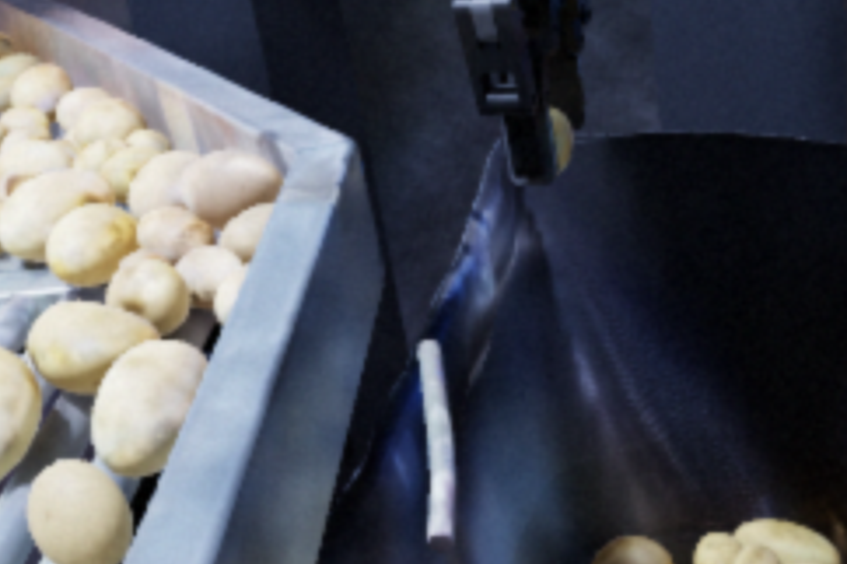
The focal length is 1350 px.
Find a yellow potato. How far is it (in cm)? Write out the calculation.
Pixel: (71, 257)
Edge pixels: (59, 276), (125, 210)
Span in pixels = sqrt((125 - 59)**2 + (276 - 210)**2) = 93 px
True span ~ 4.5 cm
Distance from the camera = focal length * true span / span in pixels = 1350 * 4.5 / 93 = 65.3 cm
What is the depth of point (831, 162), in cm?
76.8
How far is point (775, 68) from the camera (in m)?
0.98
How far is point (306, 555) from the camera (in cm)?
46.4
